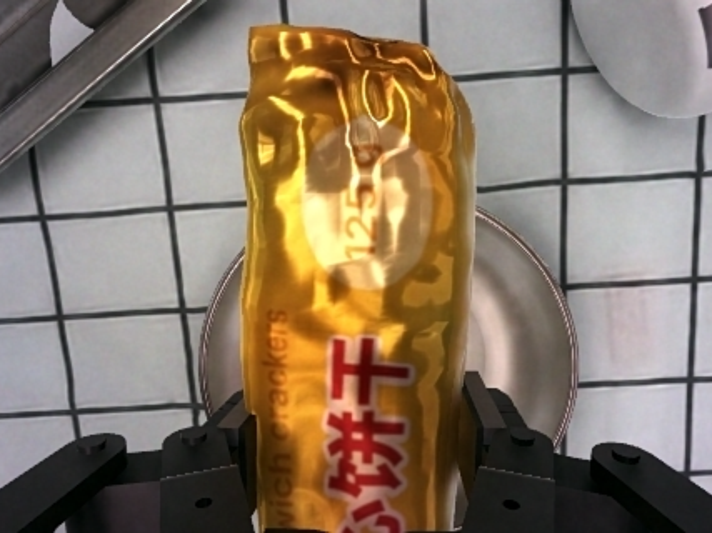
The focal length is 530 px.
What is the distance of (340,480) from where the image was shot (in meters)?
0.118

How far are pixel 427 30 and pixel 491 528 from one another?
6.06 inches

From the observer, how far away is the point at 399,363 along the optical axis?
0.372ft

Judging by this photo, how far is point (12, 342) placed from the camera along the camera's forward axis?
0.201 metres

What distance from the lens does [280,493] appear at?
0.118 m

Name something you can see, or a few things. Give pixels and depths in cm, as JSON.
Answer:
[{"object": "gold snack packet", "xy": [396, 247], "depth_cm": 10.4}]

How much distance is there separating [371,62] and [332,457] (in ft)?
0.276

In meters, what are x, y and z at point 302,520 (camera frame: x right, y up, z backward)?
(-0.012, -0.057, -0.119)

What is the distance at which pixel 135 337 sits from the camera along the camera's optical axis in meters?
0.198

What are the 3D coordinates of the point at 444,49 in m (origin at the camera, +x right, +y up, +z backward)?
(0.030, 0.073, -0.176)

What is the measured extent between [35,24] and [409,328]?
0.544ft

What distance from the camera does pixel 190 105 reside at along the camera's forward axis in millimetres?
182

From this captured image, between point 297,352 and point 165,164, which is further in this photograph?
point 165,164

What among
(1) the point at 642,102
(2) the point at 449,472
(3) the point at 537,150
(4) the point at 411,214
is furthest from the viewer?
(3) the point at 537,150

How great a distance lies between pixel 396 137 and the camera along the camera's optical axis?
101 mm

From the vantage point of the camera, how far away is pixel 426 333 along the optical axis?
11.1cm

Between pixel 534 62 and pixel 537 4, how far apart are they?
0.018 m

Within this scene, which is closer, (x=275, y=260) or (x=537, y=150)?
(x=275, y=260)
